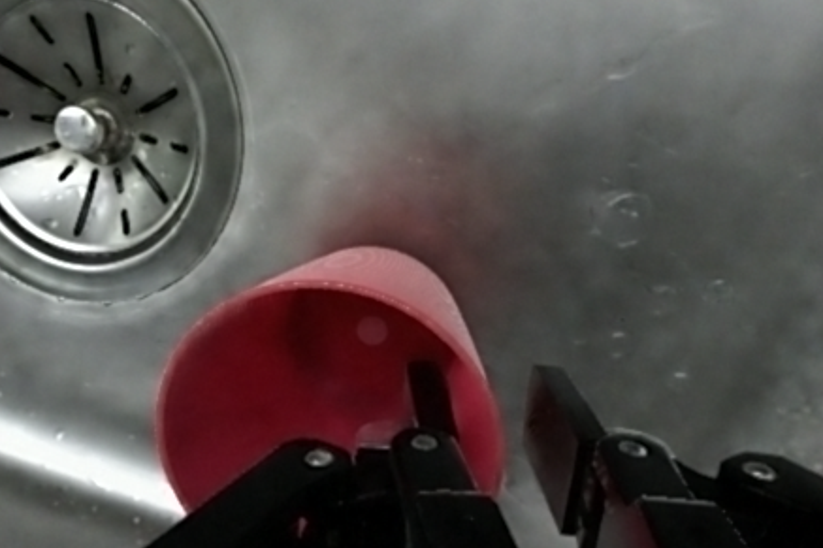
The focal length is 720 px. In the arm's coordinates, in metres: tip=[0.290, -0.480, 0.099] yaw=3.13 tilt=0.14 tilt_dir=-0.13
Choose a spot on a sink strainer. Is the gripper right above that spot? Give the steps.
Sink strainer: at (106, 108)
Spot straight below the gripper: (475, 378)
Error right in the picture ≈ -0.129 m
Error up in the picture ≈ 0.060 m
Picture right, in the arm's axes = (cos(yaw), sin(yaw)) = (cos(3.13), sin(3.13)) = (-1.000, 0.012)
Picture up, in the arm's axes = (-sin(yaw), cos(yaw)) = (-0.012, -1.000)
Move = error right * picture right + error up * picture up = -0.129 * (-1.000, 0.012) + 0.060 * (-0.012, -1.000) = (0.128, -0.062) m
New position = tip + move = (0.290, -0.480) + (0.128, -0.062) = (0.418, -0.542) m
Length of the move = sqrt(0.128^2 + (-0.062)^2) = 0.142 m
Lined up (within 0.02 m)? 0.142 >= 0.02, so no
